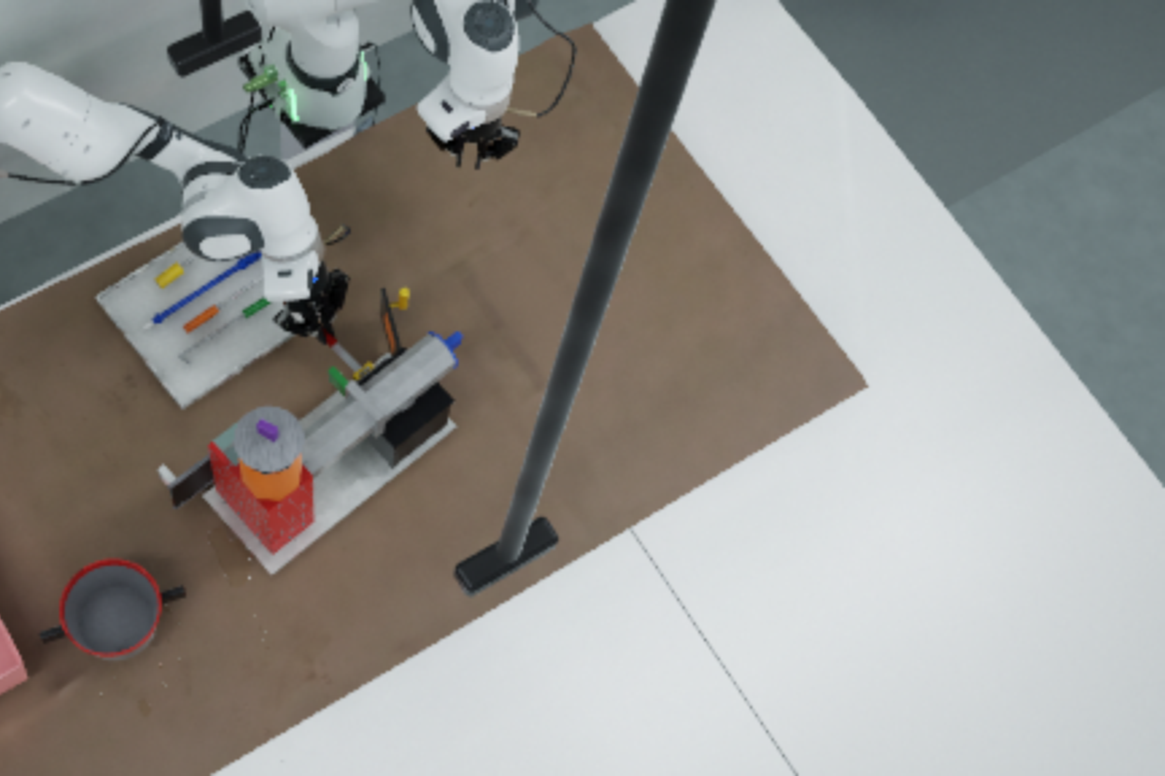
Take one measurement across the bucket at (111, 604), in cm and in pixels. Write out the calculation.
Actual size ≈ 15.0 cm
Edge pixels: (62, 590), (153, 633)
Size in pixels = sqrt((153 - 62)^2 + (633 - 590)^2) = 101 px
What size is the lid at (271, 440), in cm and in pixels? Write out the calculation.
Actual size ≈ 9.0 cm
Edge pixels: (235, 440), (304, 440)
Size in pixels = 304 - 235 = 69 px
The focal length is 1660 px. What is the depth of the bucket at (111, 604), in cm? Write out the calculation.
Depth = focal length * actual size / size in pixels = 1660 * 15.0 / 101 = 246.5 cm
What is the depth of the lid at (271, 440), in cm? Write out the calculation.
Depth = focal length * actual size / size in pixels = 1660 * 9.0 / 69 = 216.5 cm
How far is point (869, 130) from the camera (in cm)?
284.7
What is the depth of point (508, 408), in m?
2.570
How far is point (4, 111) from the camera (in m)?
2.091
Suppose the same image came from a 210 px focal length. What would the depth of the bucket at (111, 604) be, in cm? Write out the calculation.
Depth = focal length * actual size / size in pixels = 210 * 15.0 / 101 = 31.2 cm
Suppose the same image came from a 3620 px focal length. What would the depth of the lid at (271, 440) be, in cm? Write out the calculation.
Depth = focal length * actual size / size in pixels = 3620 * 9.0 / 69 = 472.2 cm
